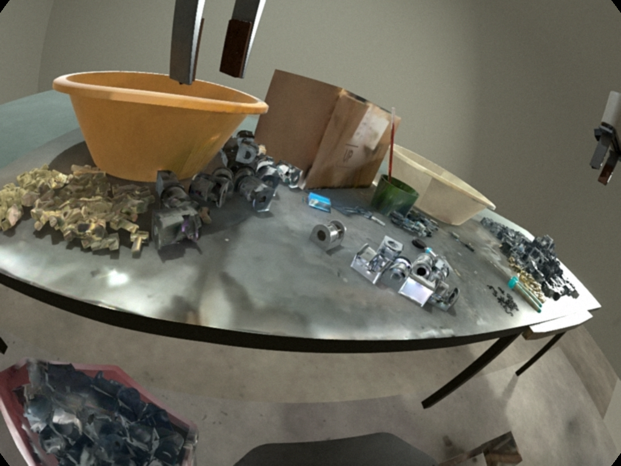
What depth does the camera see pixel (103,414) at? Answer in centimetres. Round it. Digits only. 18
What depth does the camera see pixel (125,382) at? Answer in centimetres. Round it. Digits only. 26
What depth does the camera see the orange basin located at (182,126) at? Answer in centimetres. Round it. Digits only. 26
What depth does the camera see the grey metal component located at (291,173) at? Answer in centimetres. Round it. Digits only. 46
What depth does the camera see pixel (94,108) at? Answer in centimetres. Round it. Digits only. 20
